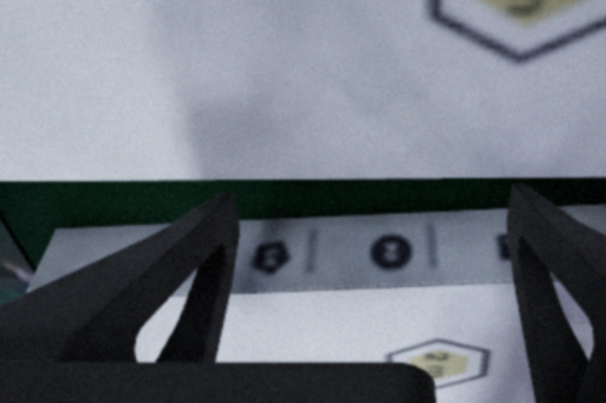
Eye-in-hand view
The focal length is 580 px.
Measured at the fingertips, my distance to the point at 7,210 is thirteen centimetres.
